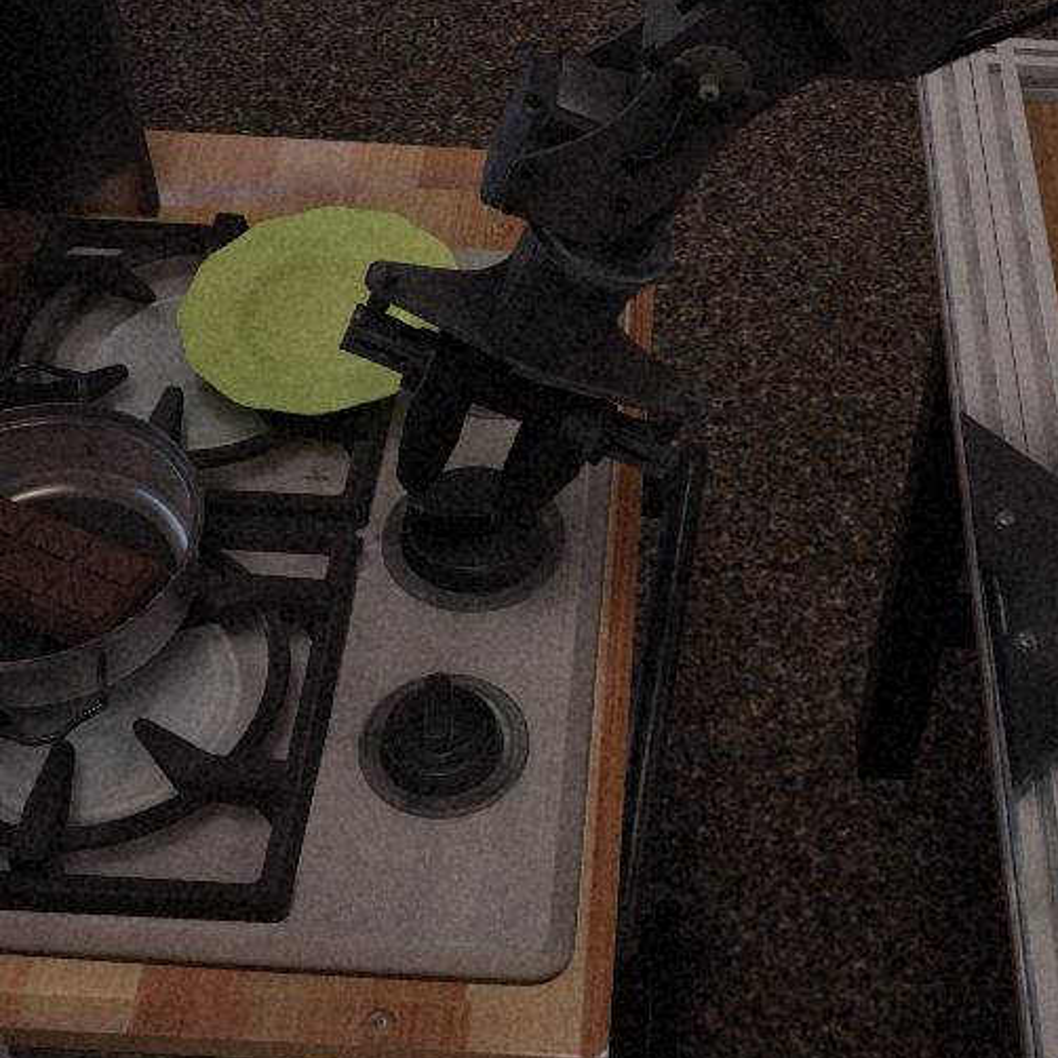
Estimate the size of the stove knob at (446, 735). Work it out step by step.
Real size ≈ 3.5 cm
Endpoints: (397, 785), (483, 699)
Apparent size = √((483 - 397)² + (785 - 699)²) = 122 px
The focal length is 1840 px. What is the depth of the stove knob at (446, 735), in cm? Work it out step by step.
Depth = focal length · real size / apparent size = 1840 · 3.5 / 122 = 52.8 cm
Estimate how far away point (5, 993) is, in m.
0.492
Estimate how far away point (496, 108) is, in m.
1.658
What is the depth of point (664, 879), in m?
1.118
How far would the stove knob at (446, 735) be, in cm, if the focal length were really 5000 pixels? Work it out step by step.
Depth = focal length · real size / apparent size = 5000 · 3.5 / 122 = 143.4 cm
